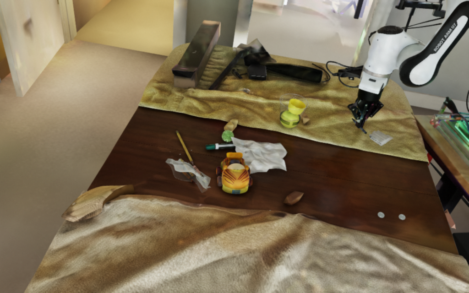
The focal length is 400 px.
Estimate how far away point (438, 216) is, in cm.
116.3
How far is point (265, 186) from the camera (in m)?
1.18
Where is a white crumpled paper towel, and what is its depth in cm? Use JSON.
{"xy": [271, 154], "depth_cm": 128.0}
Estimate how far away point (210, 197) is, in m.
1.12
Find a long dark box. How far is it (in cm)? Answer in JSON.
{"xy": [201, 48], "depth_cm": 165.2}
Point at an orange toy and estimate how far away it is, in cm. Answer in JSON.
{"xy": [231, 166], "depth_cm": 113.3}
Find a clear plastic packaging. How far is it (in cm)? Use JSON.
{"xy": [196, 176], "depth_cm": 110.2}
